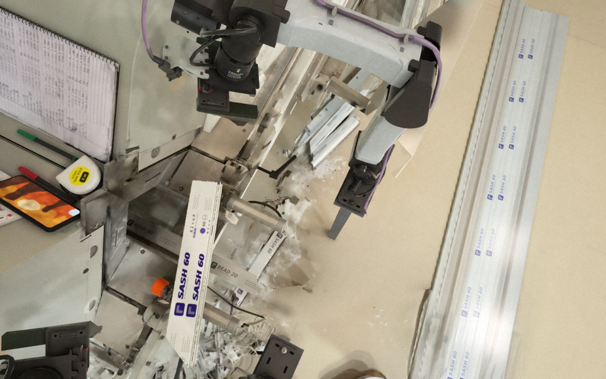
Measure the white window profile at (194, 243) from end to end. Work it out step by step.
Physical span ≈ 35.9 cm
Edges: (177, 353), (204, 181)
Apparent span = √((204 − 177)² + (353 − 181)²) = 174 px
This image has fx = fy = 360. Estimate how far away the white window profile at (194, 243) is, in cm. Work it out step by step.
Depth = focal length × physical span / apparent span = 360 × 35.9 / 174 = 74.3 cm
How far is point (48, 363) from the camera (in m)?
0.46
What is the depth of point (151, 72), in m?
0.68
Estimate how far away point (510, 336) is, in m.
1.66
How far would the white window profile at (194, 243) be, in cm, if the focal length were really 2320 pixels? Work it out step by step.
Depth = focal length × physical span / apparent span = 2320 × 35.9 / 174 = 478.7 cm
